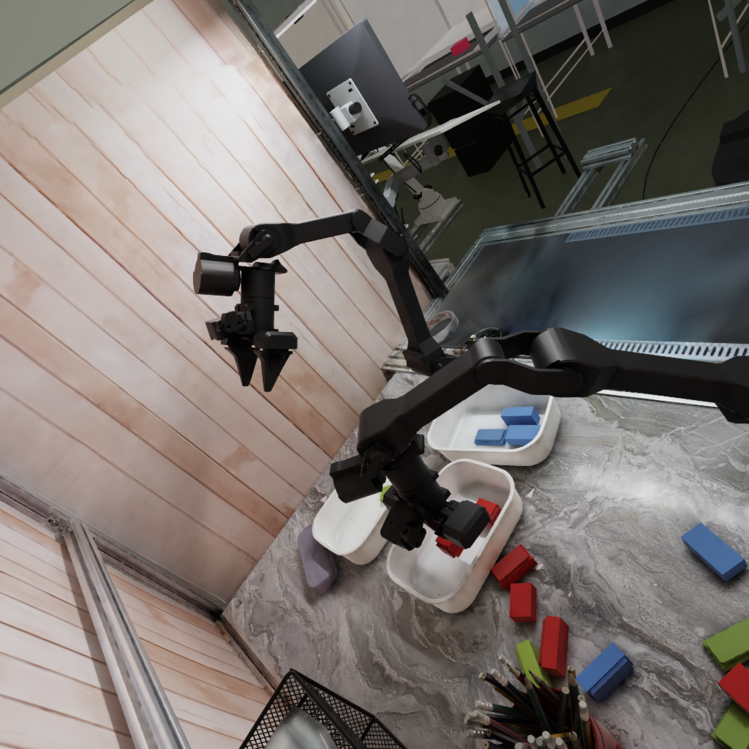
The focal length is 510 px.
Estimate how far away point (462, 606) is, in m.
0.779
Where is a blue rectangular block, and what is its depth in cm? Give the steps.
Location: (614, 660)
Endpoints: (586, 691), (624, 654)
Apparent span = sqrt((624 - 586)^2 + (691 - 654)^2) = 53 px
Real span ≈ 6.3 cm
Distance from the camera = focal length * real span / apparent span = 510 * 6.3 / 53 = 60.6 cm
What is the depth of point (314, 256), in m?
1.290
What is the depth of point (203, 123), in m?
1.103
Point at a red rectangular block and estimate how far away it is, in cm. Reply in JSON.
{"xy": [559, 642], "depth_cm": 66.0}
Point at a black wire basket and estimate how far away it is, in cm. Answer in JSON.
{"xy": [339, 723], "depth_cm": 38.2}
